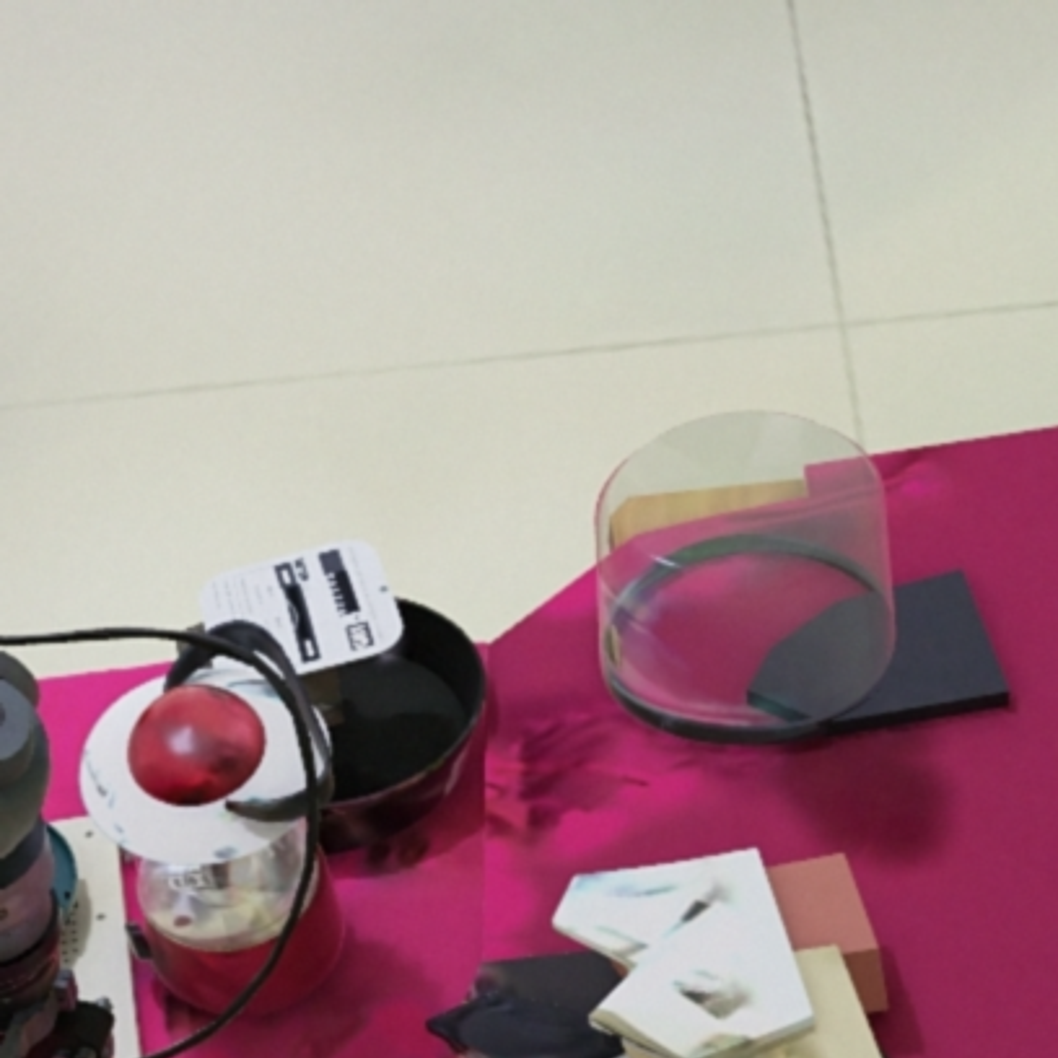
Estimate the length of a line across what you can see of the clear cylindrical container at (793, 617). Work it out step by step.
Physical size ~ 19.4 cm
Edge pixels: (758, 409), (814, 736)
Size in the image = sqrt((814 - 758)**2 + (736 - 409)**2) = 332 px
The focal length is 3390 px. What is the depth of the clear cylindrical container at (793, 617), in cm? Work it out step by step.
Depth = focal length * physical size / size in the image = 3390 * 19.4 / 332 = 198.1 cm
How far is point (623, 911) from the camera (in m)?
1.774
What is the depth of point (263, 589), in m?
1.940
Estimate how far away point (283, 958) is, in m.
1.847
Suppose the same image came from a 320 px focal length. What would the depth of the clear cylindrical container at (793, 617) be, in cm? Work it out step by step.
Depth = focal length * physical size / size in the image = 320 * 19.4 / 332 = 18.7 cm
